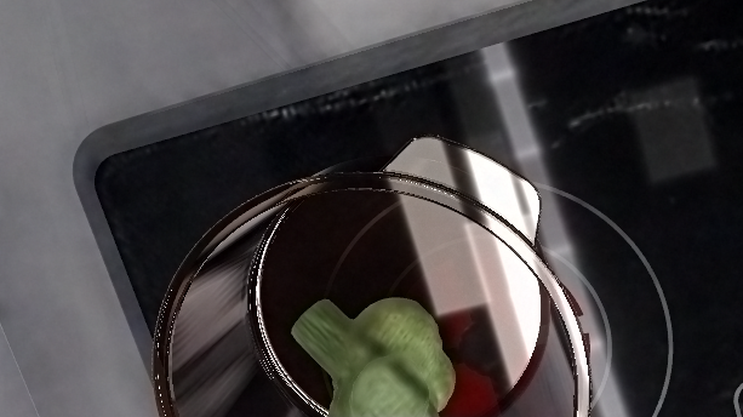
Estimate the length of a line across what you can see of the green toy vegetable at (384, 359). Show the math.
True span ≈ 3.1 cm
Edges: (316, 361), (449, 358)
Apparent span = sqrt((449 - 316)^2 + (361 - 358)^2) = 133 px
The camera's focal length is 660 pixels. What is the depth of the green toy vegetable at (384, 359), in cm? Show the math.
Distance = focal length * true span / apparent span = 660 * 3.1 / 133 = 15.4 cm
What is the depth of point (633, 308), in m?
0.16
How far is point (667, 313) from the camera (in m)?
0.16
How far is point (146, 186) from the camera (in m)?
0.17
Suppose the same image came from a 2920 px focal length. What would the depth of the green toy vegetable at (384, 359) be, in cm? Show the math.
Distance = focal length * true span / apparent span = 2920 * 3.1 / 133 = 68.1 cm
